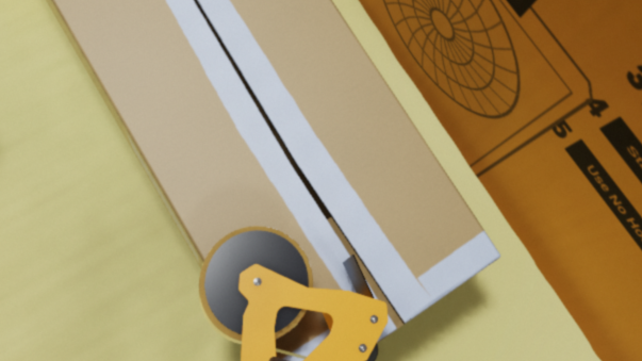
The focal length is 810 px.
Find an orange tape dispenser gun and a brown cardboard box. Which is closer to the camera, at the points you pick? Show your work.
Orange tape dispenser gun: at (247, 299), depth ~ 70.3 cm
Brown cardboard box: at (303, 120), depth ~ 84.6 cm
Compare the depths: 70.3 < 84.6
Closer: orange tape dispenser gun
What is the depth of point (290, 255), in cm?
72.6
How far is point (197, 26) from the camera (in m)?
0.862
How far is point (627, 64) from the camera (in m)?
0.663
